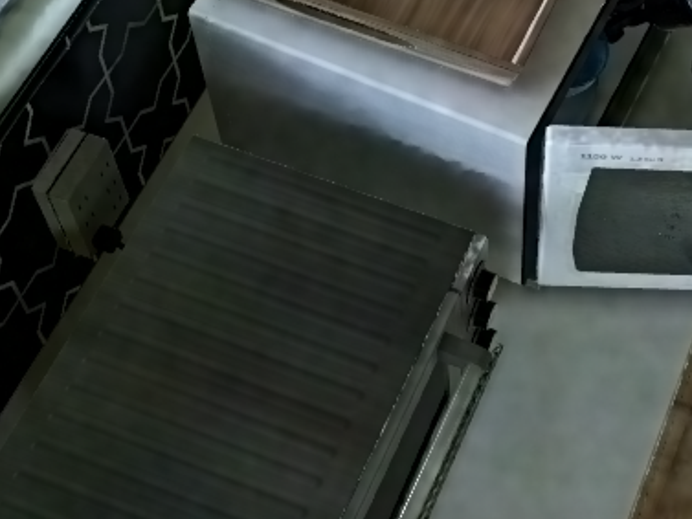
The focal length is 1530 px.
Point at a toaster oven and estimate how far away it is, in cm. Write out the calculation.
Pixel: (285, 422)
Endpoints: (60, 351), (430, 512)
Size in the image = √((430 − 60)² + (512 − 351)²) = 404 px
Actual size ≈ 36.1 cm
Depth = focal length × actual size ÷ size in the image = 1530 × 36.1 ÷ 404 = 136.7 cm
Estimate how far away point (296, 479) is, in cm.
130.8
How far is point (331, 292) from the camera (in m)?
1.41
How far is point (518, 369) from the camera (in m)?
1.65
